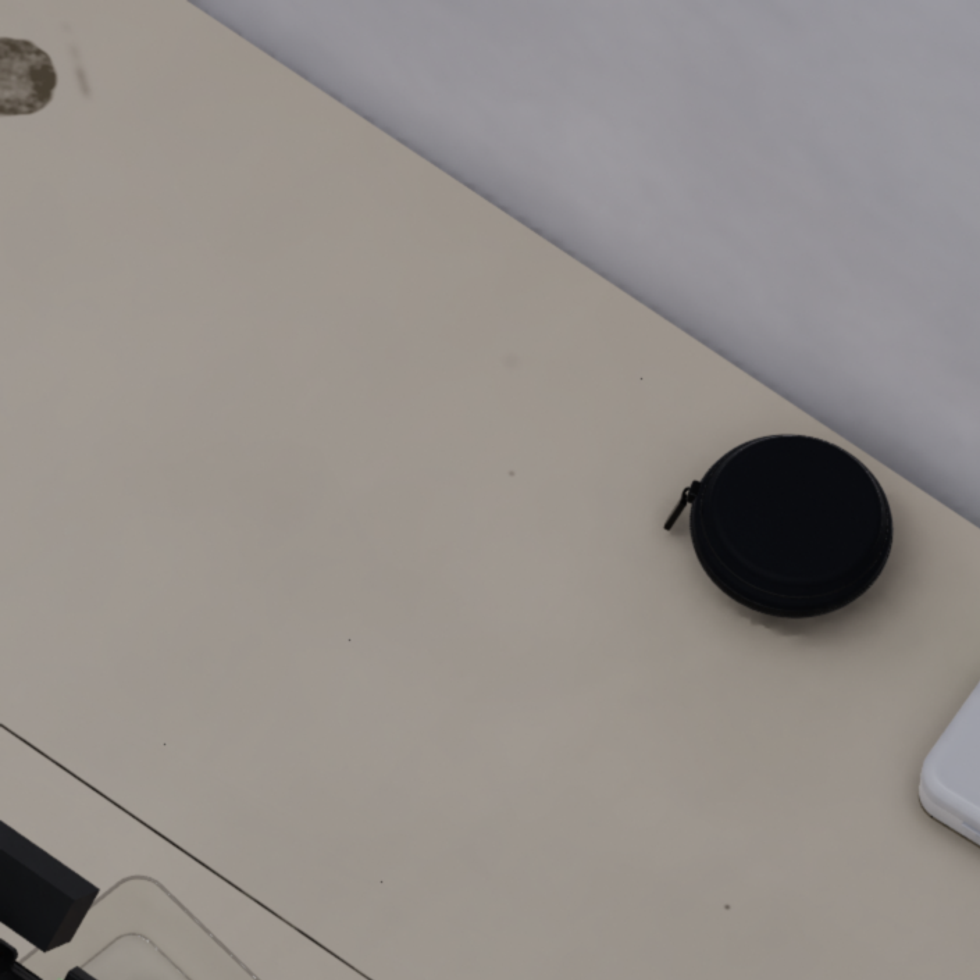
width (the black round zip case at (755, 528)) (metres) ... 0.1
camera range to the black round zip case at (755, 528) (metres) ... 2.6
